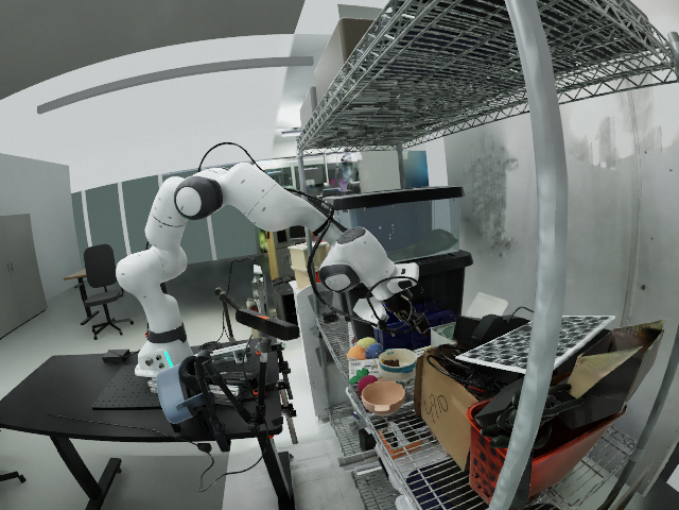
### Is it the case that the spot at 593,147 is closer to the camera than the virtual reality headset near 175,403?
A) Yes
B) No
B)

### I wonder if the spot at 490,231 is further away from the camera than the spot at 442,326.
A) No
B) Yes
B)

### Tell me how far into the scene the spot at 281,506 sits, measured from the camera.
A) 211.5 cm
B) 75.0 cm
C) 149.7 cm
D) 106.0 cm
D)

### Estimate how far from the lens the spot at 611,156 is.
A) 52.3 cm
B) 91.2 cm
B)

### Determine whether the spot at 171,262 is positioned farther from the camera than the spot at 476,151.
A) No
B) Yes
A)

### Give an estimate of the distance between the virtual reality headset near 175,403 and the spot at 281,506.
A) 83.5 cm
B) 333.3 cm
C) 41.8 cm
D) 166.8 cm
A)

